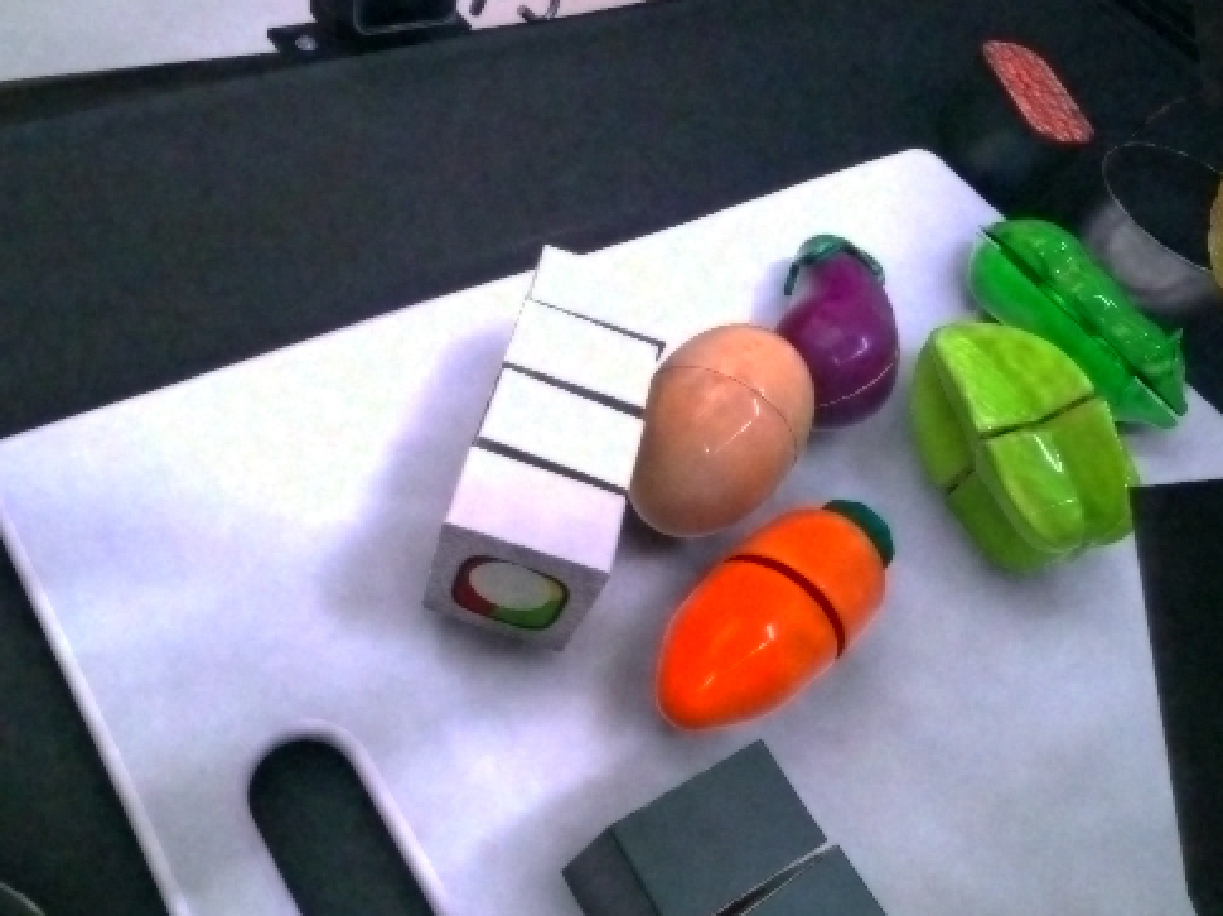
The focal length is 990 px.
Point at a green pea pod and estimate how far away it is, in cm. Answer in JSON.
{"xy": [1123, 341], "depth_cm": 30.9}
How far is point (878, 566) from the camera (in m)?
0.230
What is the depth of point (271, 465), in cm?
24.3
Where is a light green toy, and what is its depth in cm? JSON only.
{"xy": [1022, 488], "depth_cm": 25.4}
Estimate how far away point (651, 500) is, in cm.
23.8
